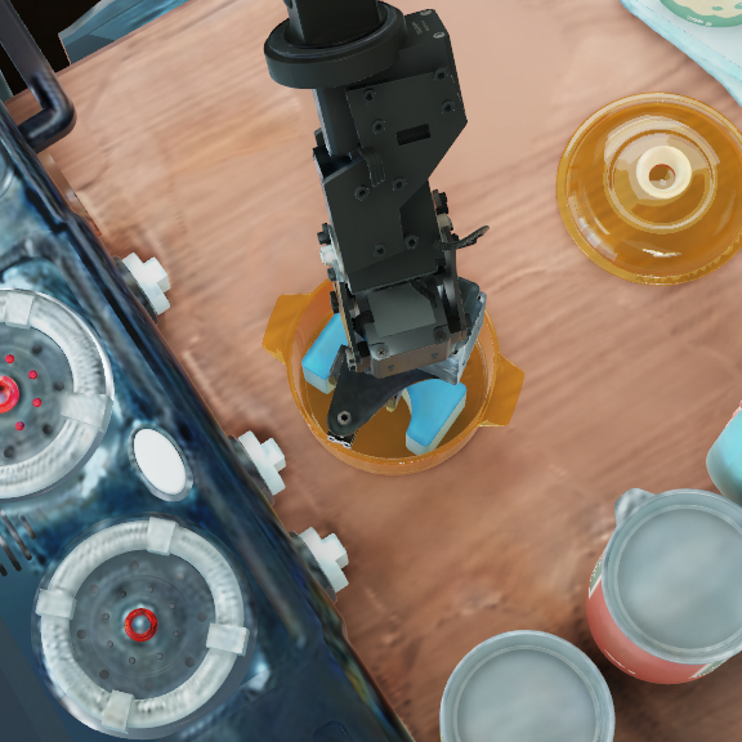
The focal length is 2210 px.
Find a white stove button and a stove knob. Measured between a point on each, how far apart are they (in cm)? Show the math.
White stove button: at (156, 450), depth ≈ 90.8 cm
Stove knob: at (338, 559), depth ≈ 90.8 cm
Offset in the image plane ≈ 8.7 cm
Depth offset = 90.8 - 90.8 = 0.0 cm
Total distance = √(offset in the image plane² + depth offset²) = √(8.7² + 0.0²) = 8.7 cm
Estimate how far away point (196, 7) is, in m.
1.000
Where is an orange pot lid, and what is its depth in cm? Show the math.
Location: (656, 214)
Edges: (649, 91), (649, 284)
Size in the image = 284 - 91 = 193 px
True size ≈ 8.7 cm
Depth = focal length × true size / size in the image = 2210 × 8.7 / 193 = 99.6 cm
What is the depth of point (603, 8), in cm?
98.6
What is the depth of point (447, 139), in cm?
73.1
